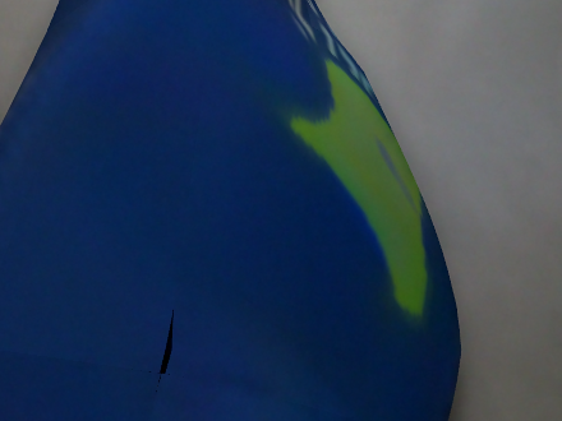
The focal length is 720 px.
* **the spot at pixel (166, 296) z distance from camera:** 204 mm.
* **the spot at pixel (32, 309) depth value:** 192 mm.
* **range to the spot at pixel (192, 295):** 207 mm.
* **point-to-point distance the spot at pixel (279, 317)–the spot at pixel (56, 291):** 68 mm.
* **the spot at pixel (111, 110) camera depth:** 240 mm.
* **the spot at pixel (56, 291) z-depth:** 197 mm.
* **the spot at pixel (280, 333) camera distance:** 221 mm.
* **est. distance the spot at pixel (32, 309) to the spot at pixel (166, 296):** 37 mm.
